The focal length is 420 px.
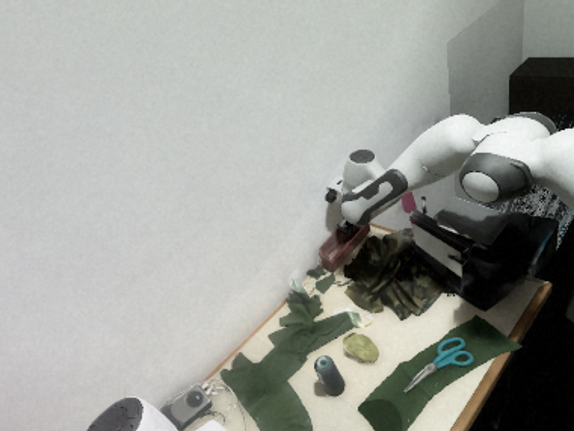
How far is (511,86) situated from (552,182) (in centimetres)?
158.6

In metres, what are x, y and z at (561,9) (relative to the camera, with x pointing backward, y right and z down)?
(-1.932, 1.238, -0.928)

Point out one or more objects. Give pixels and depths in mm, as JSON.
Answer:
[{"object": "rumpled green fabric strip", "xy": [280, 360], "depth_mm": 1190}, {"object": "black machine", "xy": [458, 226], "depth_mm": 1114}, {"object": "camouflage cloth", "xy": [378, 268], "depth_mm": 1312}]

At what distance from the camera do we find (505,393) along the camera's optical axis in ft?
4.688

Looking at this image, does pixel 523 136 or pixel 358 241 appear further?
pixel 358 241

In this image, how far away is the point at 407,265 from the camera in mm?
1302

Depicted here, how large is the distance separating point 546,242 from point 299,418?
795 millimetres

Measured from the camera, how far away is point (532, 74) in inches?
77.95

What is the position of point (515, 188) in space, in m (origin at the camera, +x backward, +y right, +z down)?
(-0.743, 0.399, -0.047)

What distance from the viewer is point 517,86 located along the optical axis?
6.709 ft

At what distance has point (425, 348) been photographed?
3.609ft

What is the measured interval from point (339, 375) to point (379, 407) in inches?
4.58

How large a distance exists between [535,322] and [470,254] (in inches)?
41.07

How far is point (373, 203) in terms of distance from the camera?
103.9 cm

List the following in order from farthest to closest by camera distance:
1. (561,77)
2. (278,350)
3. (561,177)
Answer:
(561,77)
(278,350)
(561,177)

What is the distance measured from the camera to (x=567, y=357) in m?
1.711

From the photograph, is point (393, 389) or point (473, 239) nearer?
point (393, 389)

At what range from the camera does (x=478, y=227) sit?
42.50 inches
